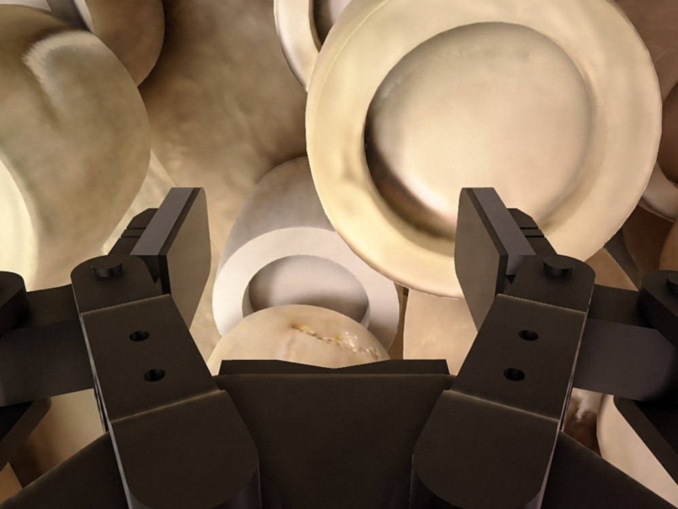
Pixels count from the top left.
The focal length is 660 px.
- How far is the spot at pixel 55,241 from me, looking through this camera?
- around 0.278 m
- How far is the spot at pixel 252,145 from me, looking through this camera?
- around 0.524 m
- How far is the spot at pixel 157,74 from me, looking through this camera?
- around 0.501 m
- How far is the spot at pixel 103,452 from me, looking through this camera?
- around 0.074 m
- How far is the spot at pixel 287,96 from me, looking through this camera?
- around 0.505 m
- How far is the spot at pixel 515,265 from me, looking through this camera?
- around 0.119 m
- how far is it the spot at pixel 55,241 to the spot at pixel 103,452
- around 0.226 m
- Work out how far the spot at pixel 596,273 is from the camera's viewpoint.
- around 0.316 m
